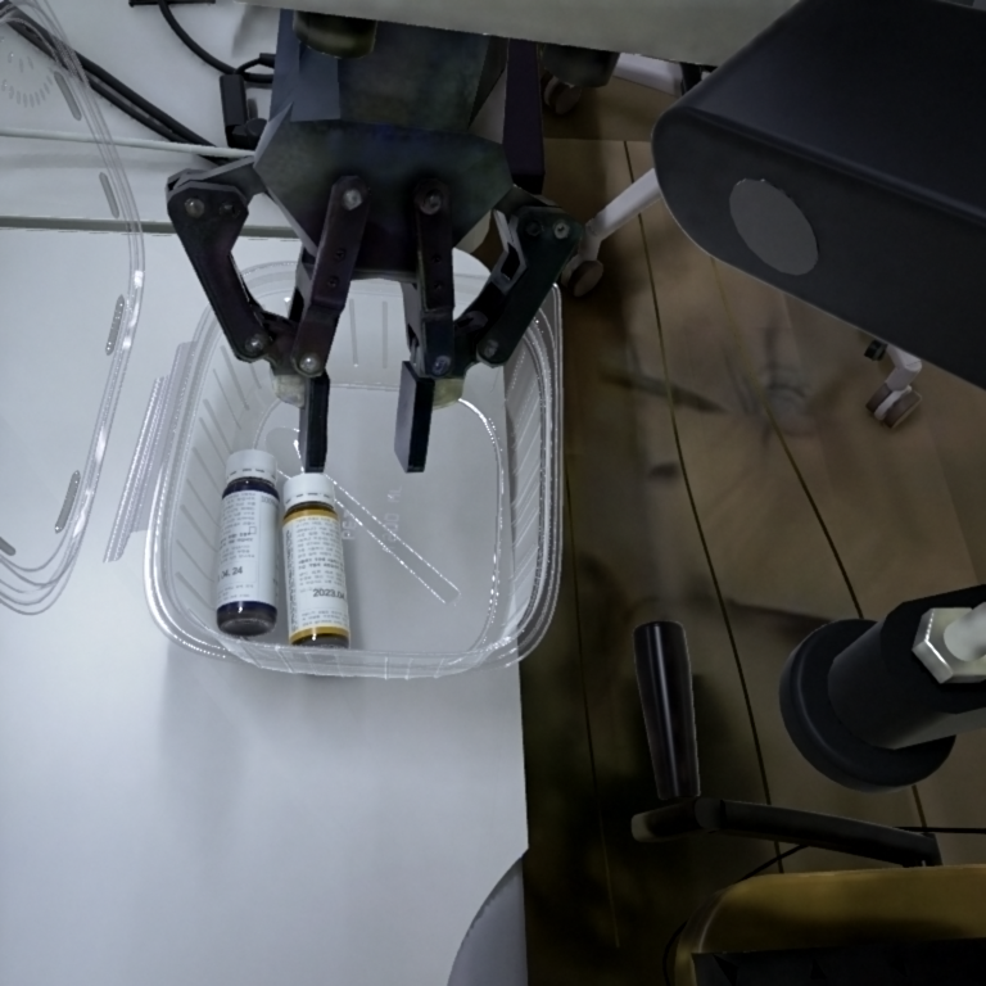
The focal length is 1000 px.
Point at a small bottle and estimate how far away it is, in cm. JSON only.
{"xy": [325, 582], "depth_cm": 40.2}
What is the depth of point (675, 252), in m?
1.523
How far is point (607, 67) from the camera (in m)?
0.247
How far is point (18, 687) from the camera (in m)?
0.395
